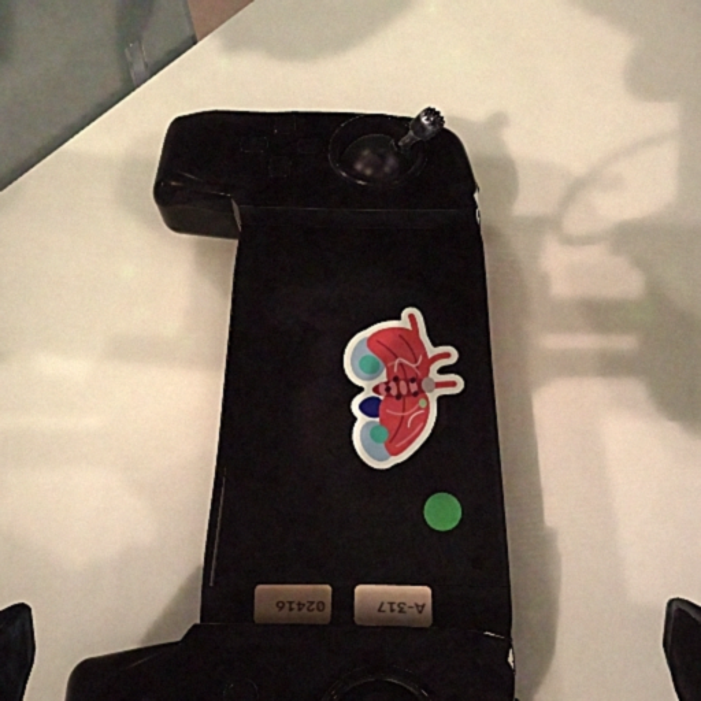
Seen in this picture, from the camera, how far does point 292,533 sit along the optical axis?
0.613ft

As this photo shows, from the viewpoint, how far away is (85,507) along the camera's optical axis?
0.221 m

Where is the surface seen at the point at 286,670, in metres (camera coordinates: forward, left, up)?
(0.162, 0.015, -0.074)

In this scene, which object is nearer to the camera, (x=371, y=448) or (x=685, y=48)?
(x=371, y=448)

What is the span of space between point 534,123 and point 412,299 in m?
0.117

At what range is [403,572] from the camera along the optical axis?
18.2cm

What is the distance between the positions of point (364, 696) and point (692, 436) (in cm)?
13.6

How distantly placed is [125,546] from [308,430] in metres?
0.071

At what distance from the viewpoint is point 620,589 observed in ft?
0.675

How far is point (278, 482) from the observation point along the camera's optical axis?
19.2 cm

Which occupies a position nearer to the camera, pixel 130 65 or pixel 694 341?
pixel 694 341

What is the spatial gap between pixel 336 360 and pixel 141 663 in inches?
3.74

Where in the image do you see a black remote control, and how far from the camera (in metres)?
(371, 284), 0.222 metres

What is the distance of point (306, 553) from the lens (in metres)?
0.185

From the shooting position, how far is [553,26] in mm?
312

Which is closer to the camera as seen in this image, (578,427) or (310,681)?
(310,681)

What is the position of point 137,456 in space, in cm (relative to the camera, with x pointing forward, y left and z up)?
(22.8, 7.0, -3.5)

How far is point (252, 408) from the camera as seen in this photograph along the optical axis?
201 millimetres
